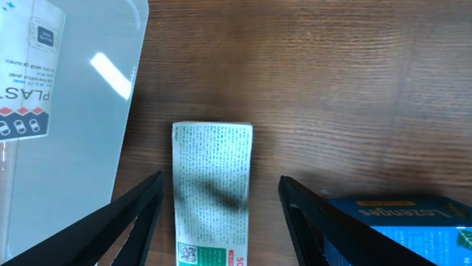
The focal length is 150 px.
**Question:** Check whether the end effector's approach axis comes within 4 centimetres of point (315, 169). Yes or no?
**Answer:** No

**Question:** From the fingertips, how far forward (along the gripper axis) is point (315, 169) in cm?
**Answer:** Roughly 1.7 centimetres.

